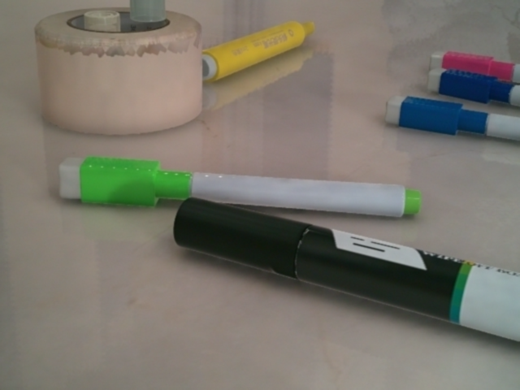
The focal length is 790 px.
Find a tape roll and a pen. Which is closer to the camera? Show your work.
Tape roll: pixel (113, 81), depth ≈ 31.0 cm
Pen: pixel (384, 278), depth ≈ 19.7 cm
Comparison: 19.7 < 31.0
Closer: pen
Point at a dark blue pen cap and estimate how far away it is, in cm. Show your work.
Pixel: (454, 81)
Edges: (427, 77), (509, 94)
Apparent size = √((509 - 427)² + (94 - 77)²) = 84 px
Physical size ≈ 4.0 cm
Depth = focal length × physical size / apparent size = 790 × 4.0 / 84 = 37.6 cm
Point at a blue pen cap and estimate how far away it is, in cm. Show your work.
Pixel: (416, 108)
Edges: (386, 109), (485, 123)
Apparent size = √((485 - 386)² + (123 - 109)²) = 100 px
Physical size ≈ 4.1 cm
Depth = focal length × physical size / apparent size = 790 × 4.1 / 100 = 32.4 cm
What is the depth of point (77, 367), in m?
0.18
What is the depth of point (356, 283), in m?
0.20
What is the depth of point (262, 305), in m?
0.20
